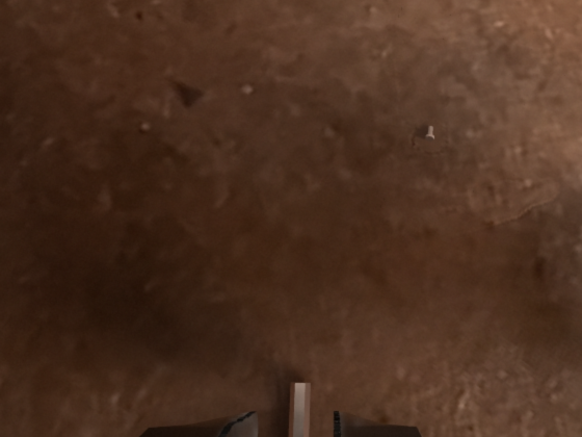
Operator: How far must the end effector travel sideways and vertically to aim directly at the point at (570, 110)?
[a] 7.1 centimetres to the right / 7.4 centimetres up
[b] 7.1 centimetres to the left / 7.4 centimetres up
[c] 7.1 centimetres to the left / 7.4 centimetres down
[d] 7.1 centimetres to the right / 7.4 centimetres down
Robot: [a]
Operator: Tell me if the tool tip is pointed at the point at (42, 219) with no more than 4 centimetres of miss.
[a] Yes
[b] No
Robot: [b]
